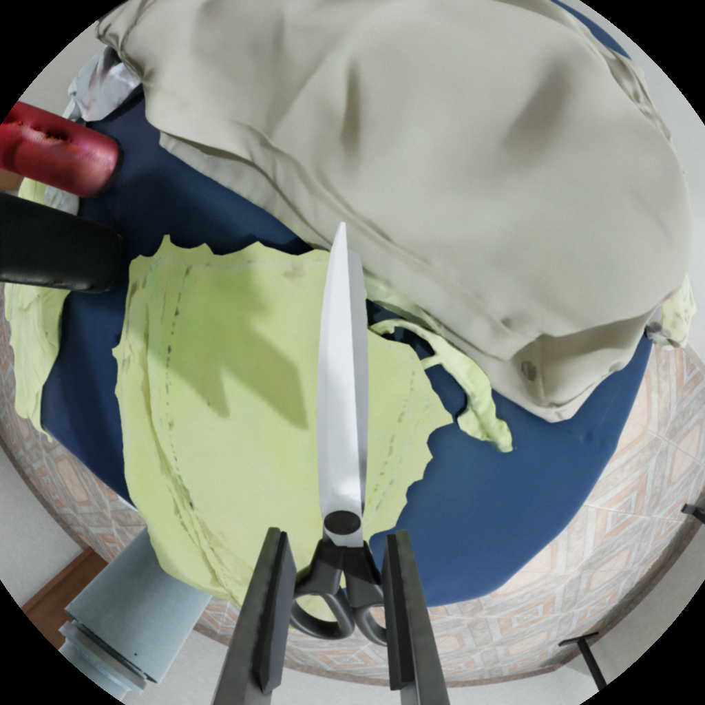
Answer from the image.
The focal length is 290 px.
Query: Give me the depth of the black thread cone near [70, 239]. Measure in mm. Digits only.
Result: 103
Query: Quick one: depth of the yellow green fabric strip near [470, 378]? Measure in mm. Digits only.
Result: 147
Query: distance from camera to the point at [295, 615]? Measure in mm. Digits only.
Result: 89
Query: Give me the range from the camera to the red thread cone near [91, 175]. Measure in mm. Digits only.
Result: 127
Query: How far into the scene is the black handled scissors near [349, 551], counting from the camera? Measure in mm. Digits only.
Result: 83
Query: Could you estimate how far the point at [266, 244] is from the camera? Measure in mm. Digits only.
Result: 153
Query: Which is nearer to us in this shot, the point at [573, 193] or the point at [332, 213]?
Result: point at [573, 193]
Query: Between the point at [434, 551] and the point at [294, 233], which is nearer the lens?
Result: point at [294, 233]
